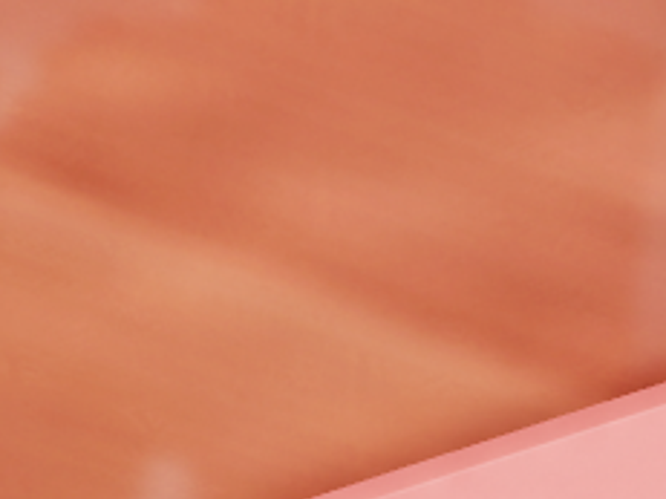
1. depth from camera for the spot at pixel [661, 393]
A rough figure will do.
The camera is 7 inches from the spot at pixel [661, 393].
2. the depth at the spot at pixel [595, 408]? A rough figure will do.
The spot at pixel [595, 408] sits about 7 inches away.
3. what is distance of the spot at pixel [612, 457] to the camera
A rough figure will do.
I'd estimate 7 inches.
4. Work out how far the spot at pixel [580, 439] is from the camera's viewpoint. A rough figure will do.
The camera is 7 inches from the spot at pixel [580, 439].
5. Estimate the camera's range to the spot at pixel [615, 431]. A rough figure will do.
Depth: 7 inches.
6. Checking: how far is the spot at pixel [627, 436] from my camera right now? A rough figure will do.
It's about 7 inches away.
